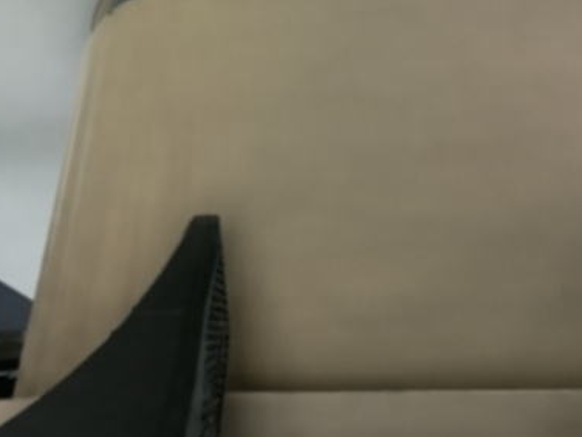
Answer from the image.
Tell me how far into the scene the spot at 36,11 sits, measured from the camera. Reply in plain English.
Its depth is about 19.2 cm.
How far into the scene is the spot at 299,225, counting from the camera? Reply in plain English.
About 13.9 cm.
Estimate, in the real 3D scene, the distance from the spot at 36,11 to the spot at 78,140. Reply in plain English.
About 5.9 cm.
